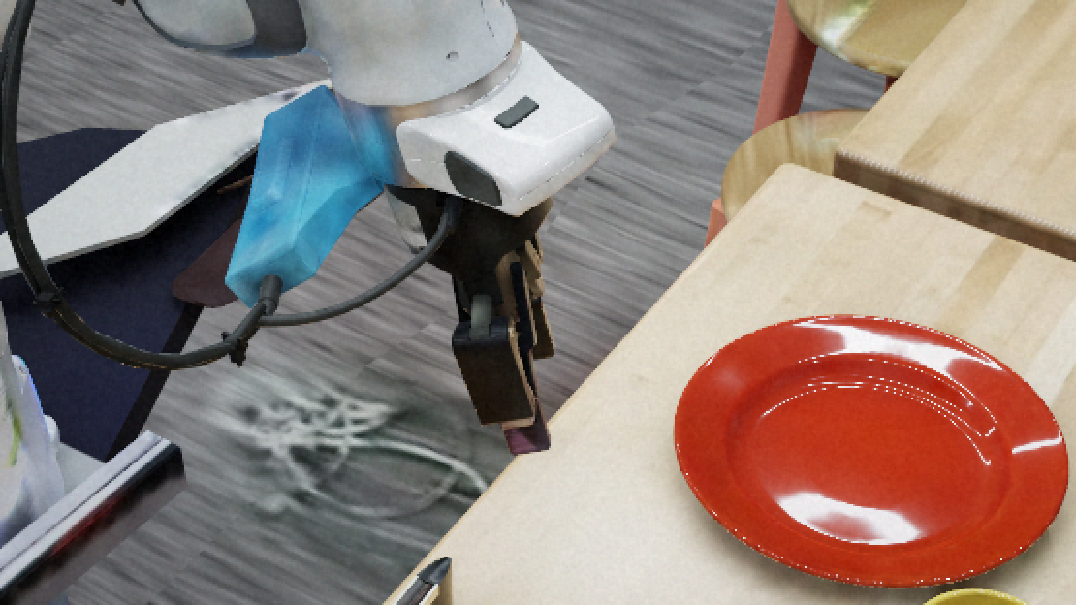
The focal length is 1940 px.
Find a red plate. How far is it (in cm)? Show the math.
Position in the image: (885, 499)
Edge pixels: (675, 423), (1067, 479)
Size in pixels = √((1067 − 675)² + (479 − 423)²) = 396 px
Real size ≈ 25.7 cm
Depth = focal length × real size / size in pixels = 1940 × 25.7 / 396 = 125.9 cm
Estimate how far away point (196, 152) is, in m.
1.594
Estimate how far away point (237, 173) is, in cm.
163.7
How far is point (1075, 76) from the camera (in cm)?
166.0
